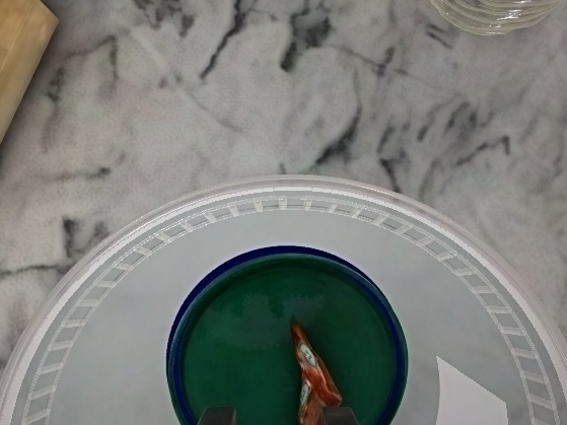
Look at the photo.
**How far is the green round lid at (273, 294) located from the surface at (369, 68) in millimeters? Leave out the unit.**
100

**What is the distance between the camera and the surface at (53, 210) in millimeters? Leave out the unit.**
265

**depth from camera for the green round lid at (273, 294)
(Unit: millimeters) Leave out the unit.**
237

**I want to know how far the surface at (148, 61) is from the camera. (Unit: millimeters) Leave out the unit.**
268

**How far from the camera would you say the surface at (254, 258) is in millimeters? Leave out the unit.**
236

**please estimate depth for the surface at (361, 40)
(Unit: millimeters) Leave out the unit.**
268

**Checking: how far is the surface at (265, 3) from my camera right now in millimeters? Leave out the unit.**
269

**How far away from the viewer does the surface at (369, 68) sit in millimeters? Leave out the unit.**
268

